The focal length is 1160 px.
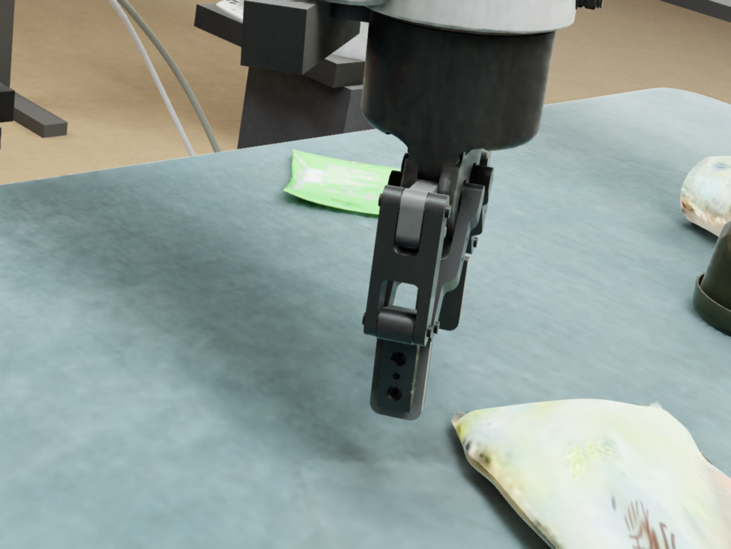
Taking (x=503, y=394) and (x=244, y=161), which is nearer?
(x=503, y=394)

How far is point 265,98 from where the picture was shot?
115.7cm

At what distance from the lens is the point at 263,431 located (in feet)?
1.719

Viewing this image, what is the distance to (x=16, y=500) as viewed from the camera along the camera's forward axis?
1.472 ft

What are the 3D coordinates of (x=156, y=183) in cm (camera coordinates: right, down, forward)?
(-13.9, -6.0, 77.2)

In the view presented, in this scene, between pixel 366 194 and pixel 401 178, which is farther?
pixel 366 194

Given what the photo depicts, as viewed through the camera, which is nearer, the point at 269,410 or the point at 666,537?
the point at 666,537

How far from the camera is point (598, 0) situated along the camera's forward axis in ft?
1.475

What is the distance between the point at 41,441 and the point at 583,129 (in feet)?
2.374

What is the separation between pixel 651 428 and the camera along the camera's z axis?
0.522m

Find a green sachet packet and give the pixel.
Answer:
(309,174)

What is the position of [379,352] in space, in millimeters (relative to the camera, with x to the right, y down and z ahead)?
(6, 32, 478)

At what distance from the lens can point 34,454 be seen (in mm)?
477

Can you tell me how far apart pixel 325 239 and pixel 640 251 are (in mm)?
236

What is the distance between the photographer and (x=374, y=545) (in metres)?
0.464

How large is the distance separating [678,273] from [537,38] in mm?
392

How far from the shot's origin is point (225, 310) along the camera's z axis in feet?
2.049

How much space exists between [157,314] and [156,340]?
28mm
